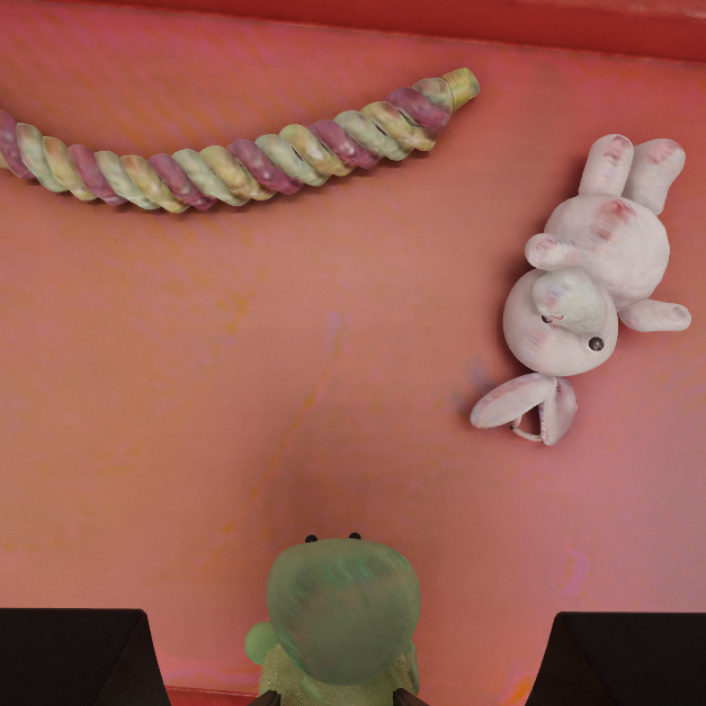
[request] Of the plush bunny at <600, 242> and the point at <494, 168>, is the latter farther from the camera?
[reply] Yes
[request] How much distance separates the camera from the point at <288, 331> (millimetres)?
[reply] 193 mm
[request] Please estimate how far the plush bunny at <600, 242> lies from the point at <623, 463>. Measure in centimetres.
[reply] 9.4 cm
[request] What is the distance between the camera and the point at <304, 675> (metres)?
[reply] 0.125 m
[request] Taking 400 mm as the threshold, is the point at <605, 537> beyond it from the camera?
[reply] No
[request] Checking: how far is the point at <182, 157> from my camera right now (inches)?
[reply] 6.8 in
